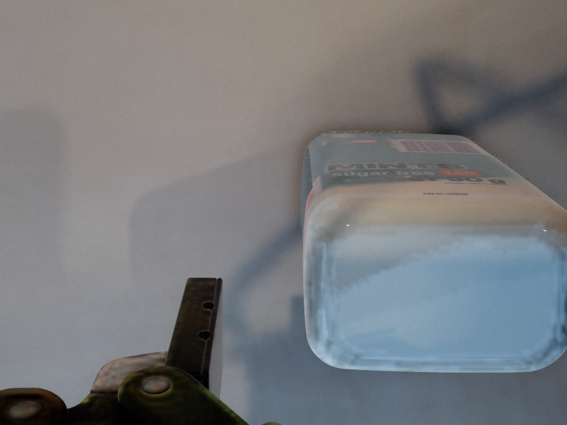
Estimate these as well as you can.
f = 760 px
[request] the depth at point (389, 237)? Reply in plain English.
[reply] It's 15.6 centimetres away.
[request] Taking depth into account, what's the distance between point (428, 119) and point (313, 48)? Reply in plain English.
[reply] ~4.4 centimetres
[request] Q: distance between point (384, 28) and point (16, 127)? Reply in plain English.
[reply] It comes to 12.3 centimetres.
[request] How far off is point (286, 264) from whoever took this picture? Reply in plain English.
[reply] The camera is 25.9 centimetres from point (286, 264).
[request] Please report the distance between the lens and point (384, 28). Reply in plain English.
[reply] Close to 23.8 centimetres.
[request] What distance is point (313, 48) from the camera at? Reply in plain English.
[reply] 23.9 centimetres, roughly.
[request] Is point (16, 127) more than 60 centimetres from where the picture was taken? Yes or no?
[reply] no
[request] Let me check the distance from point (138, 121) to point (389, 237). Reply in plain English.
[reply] Roughly 11.9 centimetres.
